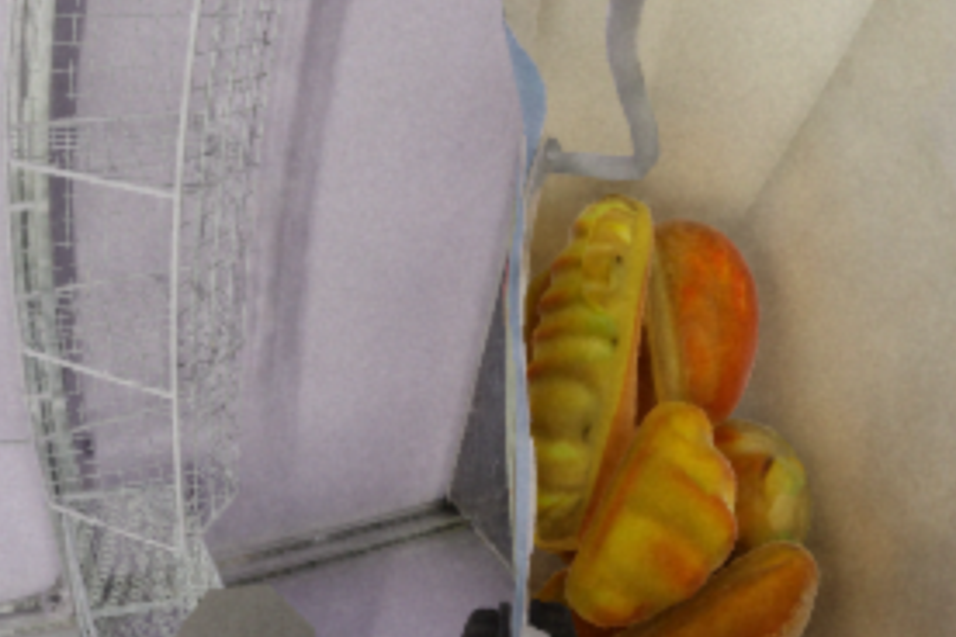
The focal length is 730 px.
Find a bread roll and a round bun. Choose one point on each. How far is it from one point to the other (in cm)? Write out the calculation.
Bread roll: at (635, 538), depth ≈ 23.6 cm
Round bun: at (708, 337), depth ≈ 27.7 cm
Difference in the image plane ≈ 7.5 cm
Depth difference = 27.7 - 23.6 = 4.1 cm
Total distance = √(difference in the image plane² + depth difference²) = √(7.5² + 4.1²) = 8.5 cm
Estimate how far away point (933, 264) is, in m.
0.186
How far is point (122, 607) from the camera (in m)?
0.534
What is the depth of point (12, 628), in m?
0.489
